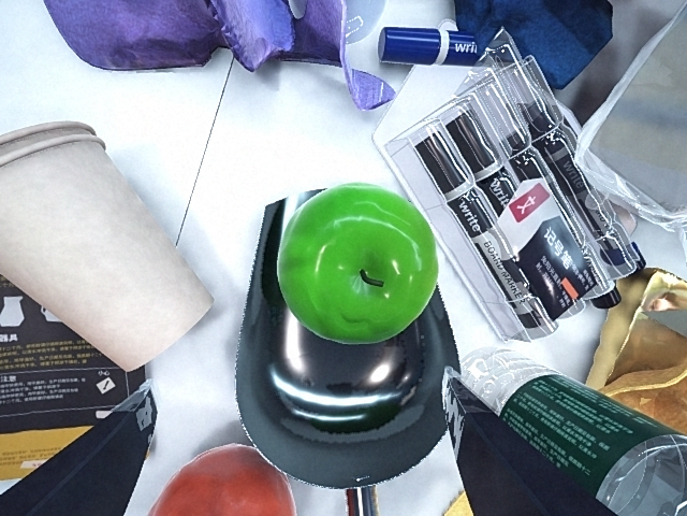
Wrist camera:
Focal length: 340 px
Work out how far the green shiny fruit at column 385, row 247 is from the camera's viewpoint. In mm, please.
about 149 mm

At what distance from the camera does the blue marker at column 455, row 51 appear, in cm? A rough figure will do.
about 20 cm

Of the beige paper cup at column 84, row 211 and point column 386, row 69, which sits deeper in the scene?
point column 386, row 69

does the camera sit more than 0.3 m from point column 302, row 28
no

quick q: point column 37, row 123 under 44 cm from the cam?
yes

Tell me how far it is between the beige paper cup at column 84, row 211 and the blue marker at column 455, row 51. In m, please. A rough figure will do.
about 0.21 m

